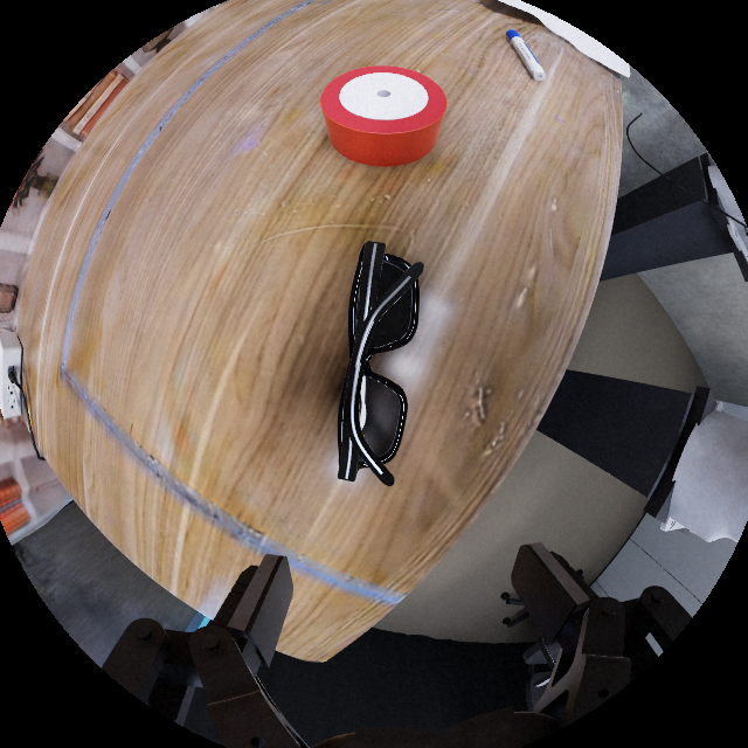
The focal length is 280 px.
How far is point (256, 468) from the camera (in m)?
0.186
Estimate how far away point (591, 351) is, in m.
1.019
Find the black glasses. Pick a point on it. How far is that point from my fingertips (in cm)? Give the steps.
Where the fingertips would meet: at (406, 566), depth: about 8.5 cm
Black glasses: at (372, 420), depth: about 17.8 cm
Forward = object depth - fingertip depth = 17.8 - 8.5 = 9.3 cm
Right of the fingertips: about -1.3 cm
Down from the fingertips: about -4.2 cm
Total distance = sqrt(forward^2 + right^2 + down^2) = sqrt(9.3^2 + (-1.3)^2 + (-4.2)^2) = 10.3 cm
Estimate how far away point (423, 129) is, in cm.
12.2
